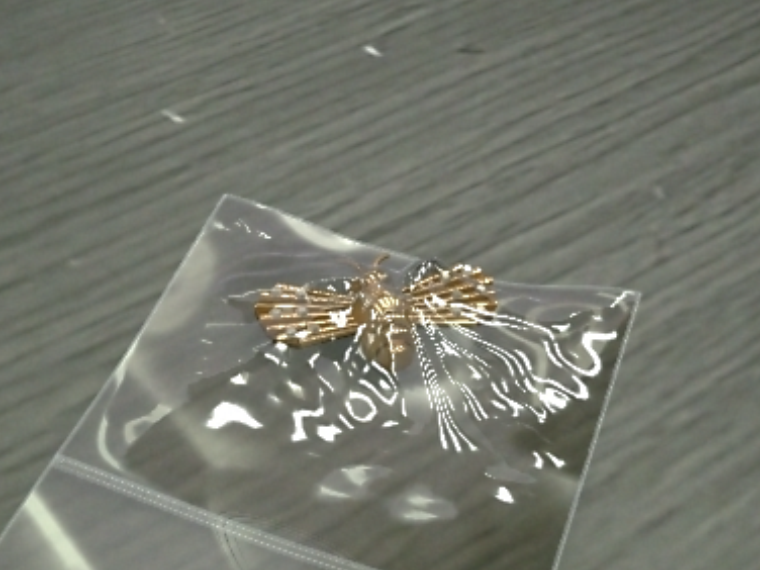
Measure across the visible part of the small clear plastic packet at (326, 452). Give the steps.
True span: about 5.6 cm
Opposite edges: (105, 383), (569, 528)
Span in the image = sqrt((569 - 105)^2 + (528 - 383)^2) = 486 px
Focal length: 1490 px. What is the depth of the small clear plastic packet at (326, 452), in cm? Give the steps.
Distance = focal length * true span / span in the image = 1490 * 5.6 / 486 = 17.2 cm
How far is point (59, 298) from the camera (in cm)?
18.7
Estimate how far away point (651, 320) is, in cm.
19.2
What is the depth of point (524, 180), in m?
0.211
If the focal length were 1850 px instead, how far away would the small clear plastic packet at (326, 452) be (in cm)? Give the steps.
Distance = focal length * true span / span in the image = 1850 * 5.6 / 486 = 21.3 cm
